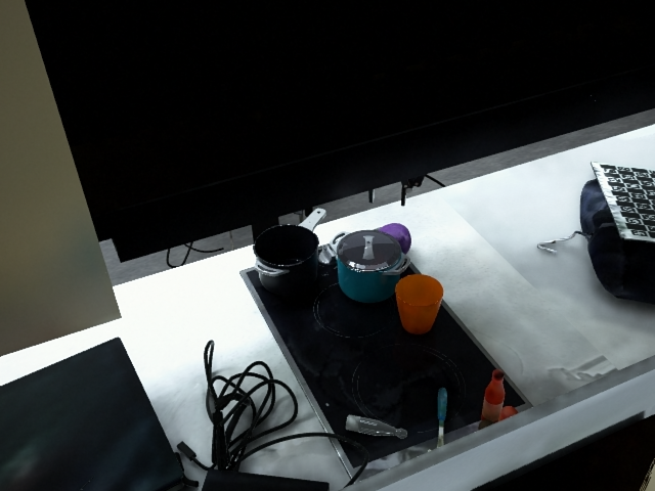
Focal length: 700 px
Question: How far is the spot at (58, 42) from me, looking through this camera?
[A] 0.402 metres
[B] 0.252 metres
[C] 0.639 metres
Answer: A

Question: Depth of the lid at pixel (369, 255) from the viewer?
[A] 0.378 metres
[B] 1.187 metres
[C] 2.103 metres
[D] 0.669 metres
Answer: B

Question: Let me know the depth of the spot at (98, 168).
[A] 0.143 metres
[B] 0.513 metres
[C] 0.271 metres
Answer: B

Question: From the camera, how far is the black pot at pixel (298, 247)?
[A] 1.308 metres
[B] 2.775 metres
Answer: A

Question: Distance, the lid at pixel (369, 255) to the spot at (98, 168)?
[A] 0.233 metres
[B] 0.409 metres
[C] 0.719 metres
[D] 1.262 metres
Answer: C

